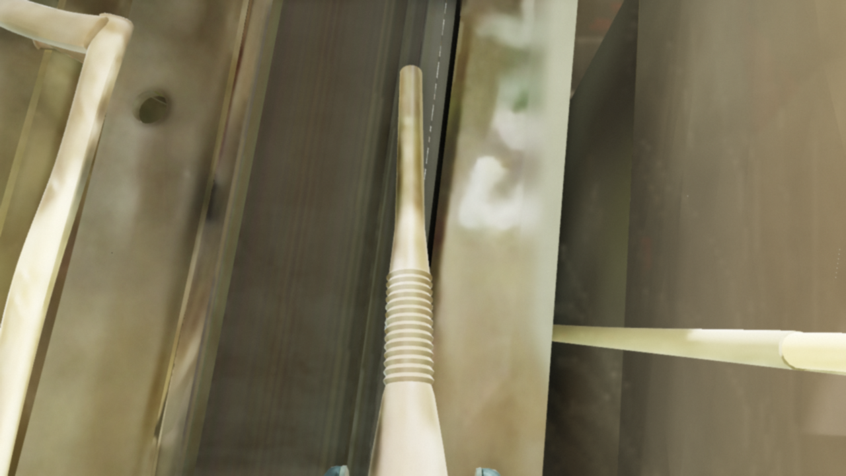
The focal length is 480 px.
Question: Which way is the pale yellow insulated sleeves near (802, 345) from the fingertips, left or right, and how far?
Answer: 2.7 in to the right

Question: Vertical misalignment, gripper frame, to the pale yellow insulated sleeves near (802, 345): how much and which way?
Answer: 1.1 in up

